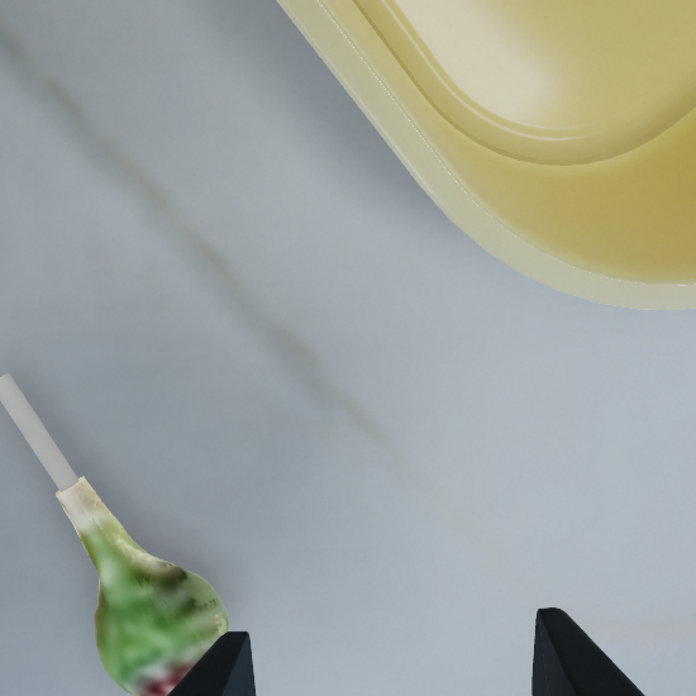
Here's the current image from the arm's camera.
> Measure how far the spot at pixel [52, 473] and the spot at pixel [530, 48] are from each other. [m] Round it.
0.14m
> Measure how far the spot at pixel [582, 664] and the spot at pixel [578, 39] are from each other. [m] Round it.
0.14m
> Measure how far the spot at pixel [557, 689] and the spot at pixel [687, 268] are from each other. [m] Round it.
0.07m
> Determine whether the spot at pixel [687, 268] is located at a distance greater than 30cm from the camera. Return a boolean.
false
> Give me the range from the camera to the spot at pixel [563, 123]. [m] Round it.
0.18m or so.
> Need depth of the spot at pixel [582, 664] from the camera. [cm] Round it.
About 9cm.
